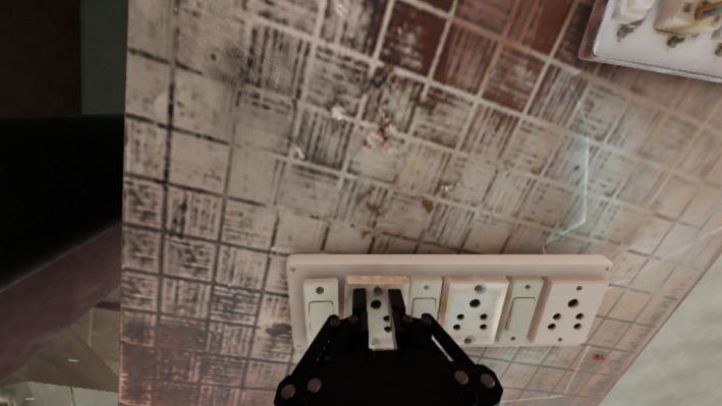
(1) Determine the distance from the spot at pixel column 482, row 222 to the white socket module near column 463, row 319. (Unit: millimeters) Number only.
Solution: 71
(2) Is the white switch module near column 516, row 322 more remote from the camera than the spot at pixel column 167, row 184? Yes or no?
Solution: Yes.
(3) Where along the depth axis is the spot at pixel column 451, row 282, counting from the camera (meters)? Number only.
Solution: 0.18
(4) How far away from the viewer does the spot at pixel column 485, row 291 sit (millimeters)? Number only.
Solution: 180
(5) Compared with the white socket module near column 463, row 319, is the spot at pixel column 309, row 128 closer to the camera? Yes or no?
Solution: Yes.
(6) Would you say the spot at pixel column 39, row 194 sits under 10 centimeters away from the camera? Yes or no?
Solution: No.
